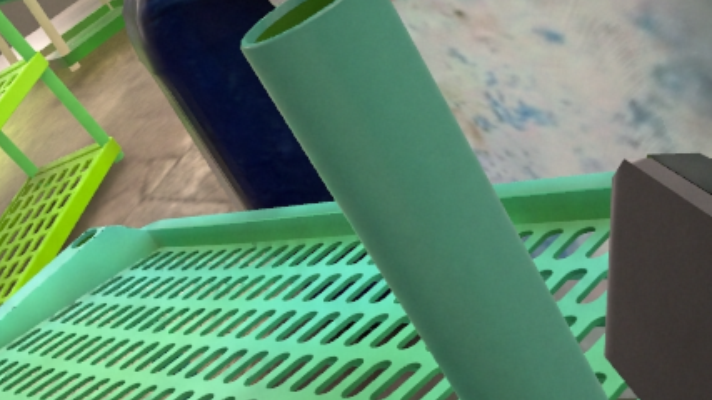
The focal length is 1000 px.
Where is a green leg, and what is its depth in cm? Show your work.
Position in the image: (527, 347)
Edges: (405, 313), (521, 240)
Size in the image = √((521 - 405)² + (313 - 240)²) = 137 px
Real size ≈ 2.3 cm
Depth = focal length × real size / size in the image = 1000 × 2.3 / 137 = 16.8 cm
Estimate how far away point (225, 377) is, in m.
0.455
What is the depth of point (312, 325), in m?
0.466
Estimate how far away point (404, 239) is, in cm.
15.8
